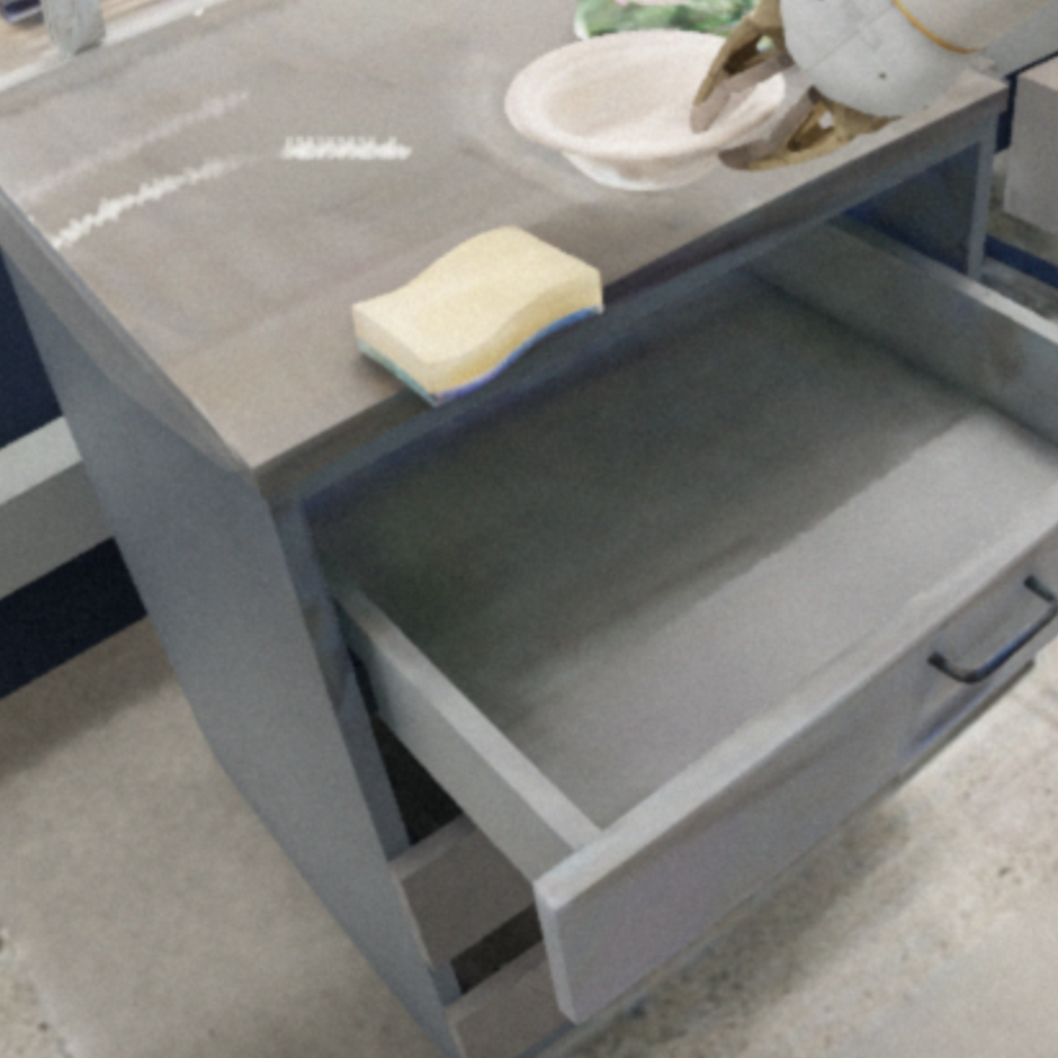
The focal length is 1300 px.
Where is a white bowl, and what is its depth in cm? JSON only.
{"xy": [601, 127], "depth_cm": 73.2}
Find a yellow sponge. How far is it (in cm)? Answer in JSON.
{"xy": [487, 294], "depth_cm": 65.7}
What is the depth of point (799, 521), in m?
0.90
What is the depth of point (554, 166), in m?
0.81
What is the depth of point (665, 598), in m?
0.85
